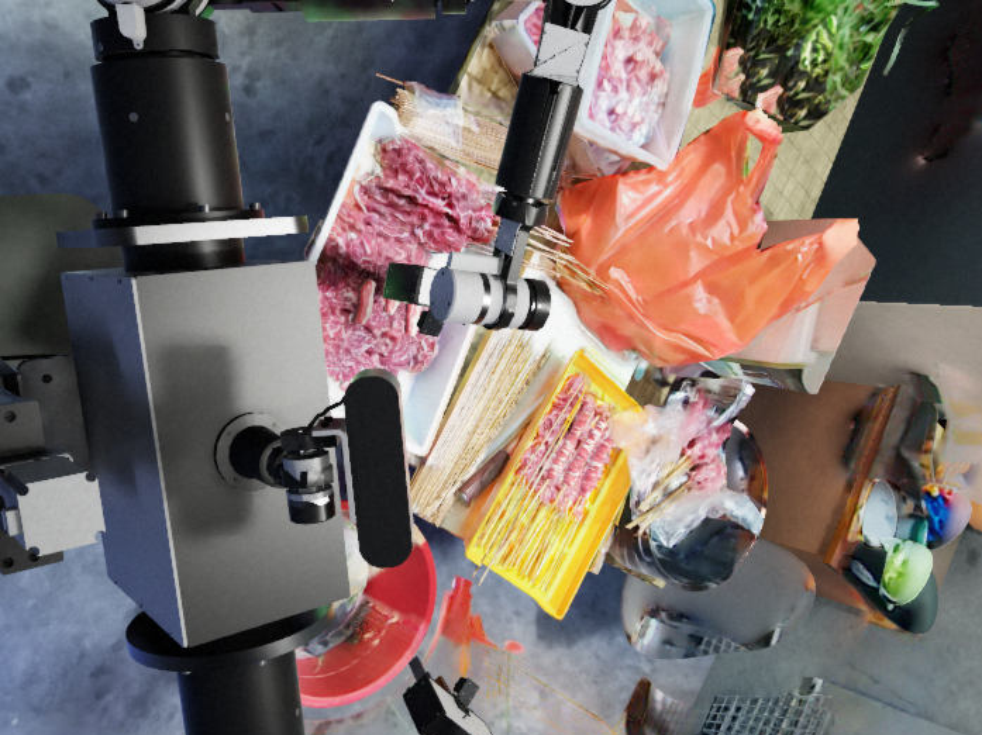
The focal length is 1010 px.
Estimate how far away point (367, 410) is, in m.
0.789
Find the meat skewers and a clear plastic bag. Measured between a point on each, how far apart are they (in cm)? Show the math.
Meat skewers: at (567, 500), depth: about 152.1 cm
Clear plastic bag: at (686, 413), depth: about 156.6 cm
Difference across the image: about 22.9 cm
Depth difference = 156.6 - 152.1 = 4.5 cm
Distance = sqrt(difference across the image^2 + depth difference^2) = sqrt(22.9^2 + 4.5^2) = 23.3 cm
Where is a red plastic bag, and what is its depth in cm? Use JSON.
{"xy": [660, 271], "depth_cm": 145.0}
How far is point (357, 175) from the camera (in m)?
1.325
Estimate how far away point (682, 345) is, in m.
1.521
